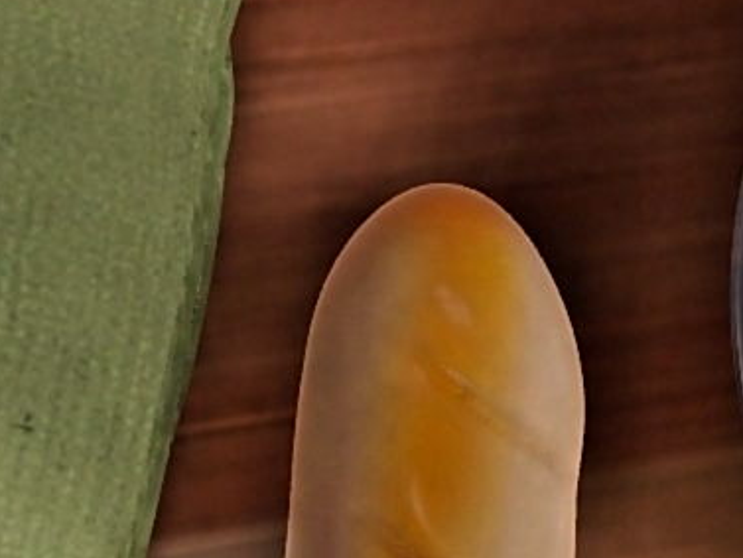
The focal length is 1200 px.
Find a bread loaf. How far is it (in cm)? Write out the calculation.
Position in the image: (442, 539)
Endpoints: (289, 494), (575, 507)
Span in pixels = √((575 − 289)² + (507 − 494)²) = 286 px
Actual span ≈ 2.7 cm
Depth = focal length × actual span ÷ span in pixels = 1200 × 2.7 ÷ 286 = 11.3 cm
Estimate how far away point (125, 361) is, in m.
0.121
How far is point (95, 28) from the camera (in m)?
0.120
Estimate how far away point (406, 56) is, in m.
0.132
